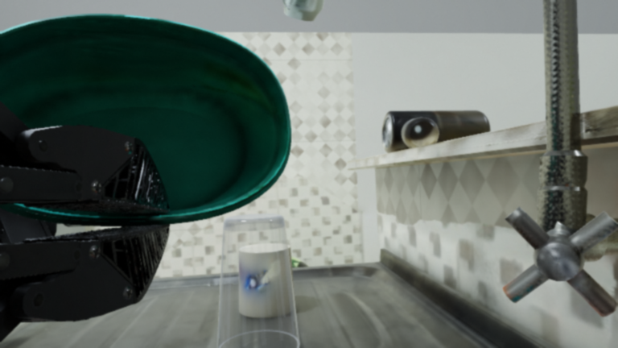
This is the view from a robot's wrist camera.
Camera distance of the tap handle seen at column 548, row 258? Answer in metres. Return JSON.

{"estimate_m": 0.165}

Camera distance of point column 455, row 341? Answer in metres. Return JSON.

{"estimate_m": 0.403}

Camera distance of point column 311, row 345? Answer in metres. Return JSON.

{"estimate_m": 0.422}

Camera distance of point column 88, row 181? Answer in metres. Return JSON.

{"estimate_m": 0.122}

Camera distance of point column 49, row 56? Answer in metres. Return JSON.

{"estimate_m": 0.187}

